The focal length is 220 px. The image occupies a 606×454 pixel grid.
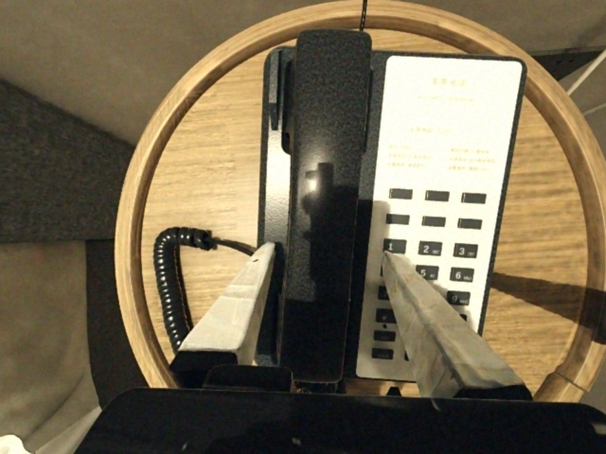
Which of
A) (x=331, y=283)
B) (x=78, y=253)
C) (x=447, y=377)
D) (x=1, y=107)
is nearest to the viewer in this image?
(x=447, y=377)

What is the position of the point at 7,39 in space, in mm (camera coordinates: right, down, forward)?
(-360, -228, 263)

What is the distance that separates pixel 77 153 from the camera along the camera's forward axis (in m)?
0.41

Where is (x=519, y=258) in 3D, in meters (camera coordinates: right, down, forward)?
(0.175, 0.026, 0.183)

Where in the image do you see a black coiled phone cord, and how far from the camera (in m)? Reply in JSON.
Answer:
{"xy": [176, 329], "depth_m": 0.171}

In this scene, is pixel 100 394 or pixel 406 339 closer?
pixel 406 339

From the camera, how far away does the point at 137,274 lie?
18.5 centimetres

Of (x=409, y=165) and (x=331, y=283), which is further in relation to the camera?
(x=409, y=165)

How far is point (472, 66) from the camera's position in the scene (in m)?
0.13

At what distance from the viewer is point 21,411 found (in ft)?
1.05

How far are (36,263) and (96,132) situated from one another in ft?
0.90

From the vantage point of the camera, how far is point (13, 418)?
1.019ft

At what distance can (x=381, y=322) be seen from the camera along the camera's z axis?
0.473 ft

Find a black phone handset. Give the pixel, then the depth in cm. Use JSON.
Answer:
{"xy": [318, 301], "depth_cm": 11.0}

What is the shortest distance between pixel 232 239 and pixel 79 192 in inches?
17.04

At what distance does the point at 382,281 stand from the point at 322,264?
0.06 metres

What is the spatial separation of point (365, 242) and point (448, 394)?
3.43 inches

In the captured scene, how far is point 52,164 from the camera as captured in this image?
14.53 inches

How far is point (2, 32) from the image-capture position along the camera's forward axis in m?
0.26
